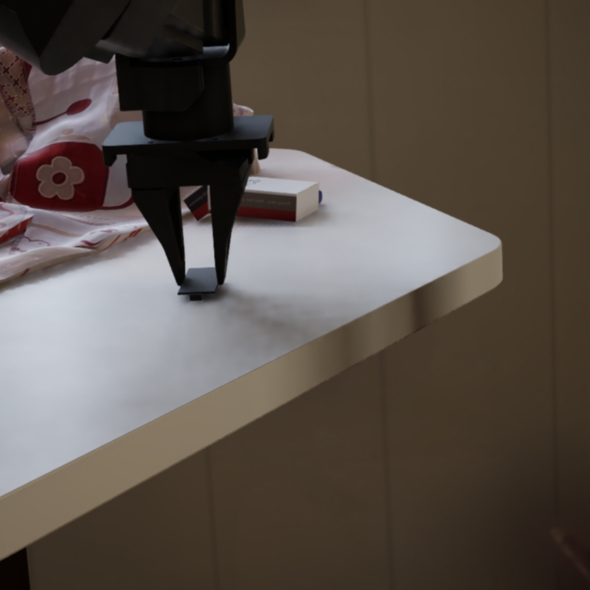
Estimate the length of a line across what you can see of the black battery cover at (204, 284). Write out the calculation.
True size ≈ 2.5 cm
Edge pixels: (181, 284), (218, 284)
Apparent size = 218 - 181 = 37 px
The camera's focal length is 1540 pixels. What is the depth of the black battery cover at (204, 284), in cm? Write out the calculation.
Distance = focal length · true size / apparent size = 1540 · 2.5 / 37 = 104.1 cm
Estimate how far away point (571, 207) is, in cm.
217.6
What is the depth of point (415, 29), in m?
2.075
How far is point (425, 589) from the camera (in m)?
2.252
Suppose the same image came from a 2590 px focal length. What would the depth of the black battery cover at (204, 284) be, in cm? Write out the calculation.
Distance = focal length · true size / apparent size = 2590 · 2.5 / 37 = 175.0 cm
